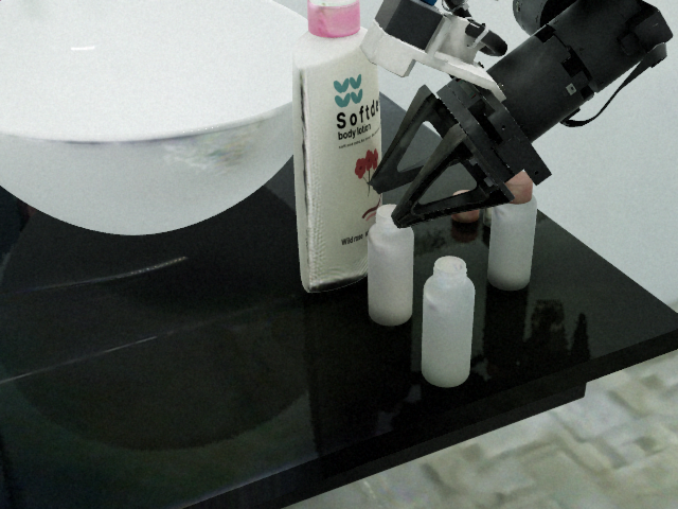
Under 100 cm from the camera, the travel bottle near (x=397, y=260)?
yes
Under 30 cm from the camera, the spot at pixel (x=587, y=305)?
no
Under 100 cm from the camera, the spot at pixel (x=257, y=279)?
yes
Under 40 cm from the camera, the spot at pixel (x=30, y=72)?
no
Under 30 cm from the camera, the spot at pixel (x=58, y=319)?
no
Under 29 cm from the camera, the spot at pixel (x=384, y=271)?
no
Measure the travel bottle near (x=397, y=260) to the spot at pixel (x=587, y=305), straight line.
Estimated: 15.5 cm.
How far off is the spot at pixel (x=71, y=451) from whoever took this picture?
Depth: 55.8 cm.
